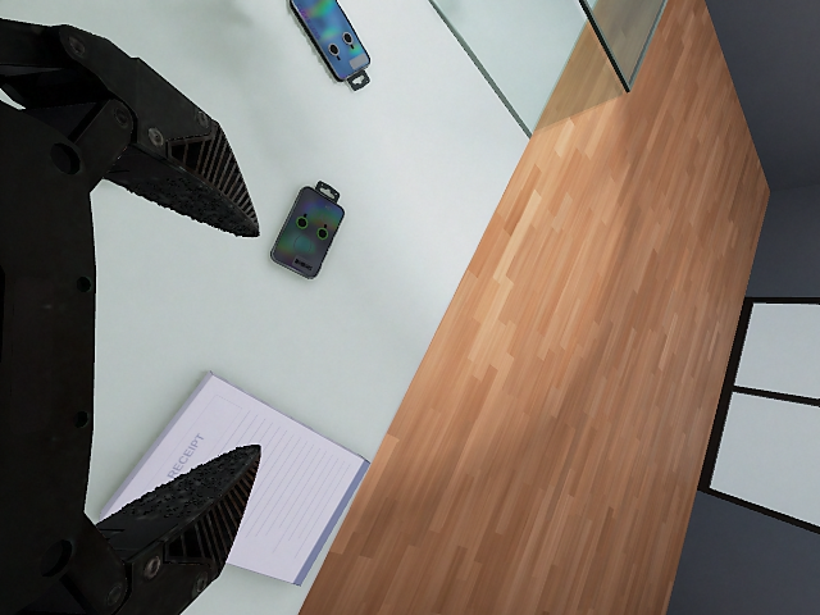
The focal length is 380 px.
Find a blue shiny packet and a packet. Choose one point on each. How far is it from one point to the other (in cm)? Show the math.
Blue shiny packet: pixel (327, 19), depth ≈ 42.2 cm
Packet: pixel (314, 235), depth ≈ 42.2 cm
Offset in the image plane ≈ 23.9 cm
Depth offset = 42.2 − 42.2 = 0.0 cm
Total distance = √(offset in the image plane² + depth offset²) = √(23.9² + 0.0²) = 23.9 cm
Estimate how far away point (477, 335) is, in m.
1.652
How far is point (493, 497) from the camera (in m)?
1.746
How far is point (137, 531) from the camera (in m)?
0.109
